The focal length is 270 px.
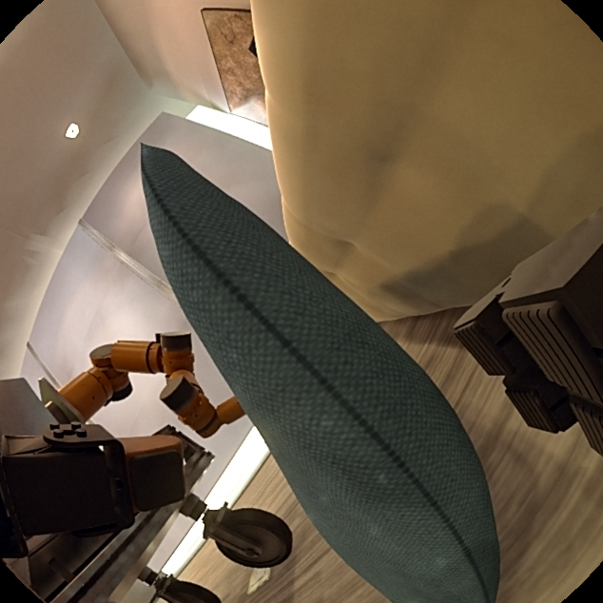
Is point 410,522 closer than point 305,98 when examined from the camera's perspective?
Yes

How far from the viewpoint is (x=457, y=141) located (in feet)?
0.391

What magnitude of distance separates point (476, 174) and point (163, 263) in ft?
0.585

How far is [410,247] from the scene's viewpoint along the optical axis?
274mm

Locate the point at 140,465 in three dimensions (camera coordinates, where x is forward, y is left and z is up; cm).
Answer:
(6.8, 5.3, -5.4)

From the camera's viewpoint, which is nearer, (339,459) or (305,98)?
(339,459)

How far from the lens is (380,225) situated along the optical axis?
0.899 ft

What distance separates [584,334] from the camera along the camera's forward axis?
23mm

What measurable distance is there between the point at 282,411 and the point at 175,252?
0.076 meters

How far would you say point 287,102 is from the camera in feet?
0.554

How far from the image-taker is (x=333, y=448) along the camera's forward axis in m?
0.101

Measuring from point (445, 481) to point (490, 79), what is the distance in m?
0.188

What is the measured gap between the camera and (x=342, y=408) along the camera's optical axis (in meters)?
0.099

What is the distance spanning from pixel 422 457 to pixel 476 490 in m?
0.050

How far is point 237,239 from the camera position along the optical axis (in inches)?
4.18

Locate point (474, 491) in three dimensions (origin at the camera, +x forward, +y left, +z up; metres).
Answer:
(0.099, -0.091, -0.100)

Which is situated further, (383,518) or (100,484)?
(383,518)
